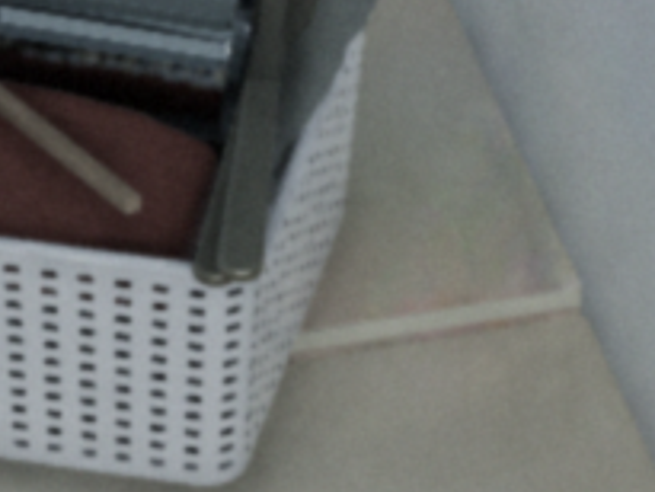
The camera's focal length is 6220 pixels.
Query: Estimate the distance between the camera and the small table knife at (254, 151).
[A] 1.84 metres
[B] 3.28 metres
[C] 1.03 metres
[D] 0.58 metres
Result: A
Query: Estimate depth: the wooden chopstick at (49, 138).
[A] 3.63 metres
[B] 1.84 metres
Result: B
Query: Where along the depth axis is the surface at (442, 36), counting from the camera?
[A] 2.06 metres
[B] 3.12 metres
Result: A
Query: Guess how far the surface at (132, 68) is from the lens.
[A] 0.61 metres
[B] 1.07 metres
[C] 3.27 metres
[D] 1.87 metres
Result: D
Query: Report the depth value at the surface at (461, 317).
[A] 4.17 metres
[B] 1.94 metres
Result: B
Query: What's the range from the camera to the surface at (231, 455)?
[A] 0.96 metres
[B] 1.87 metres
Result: B
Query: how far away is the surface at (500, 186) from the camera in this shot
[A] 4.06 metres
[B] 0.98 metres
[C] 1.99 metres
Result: C
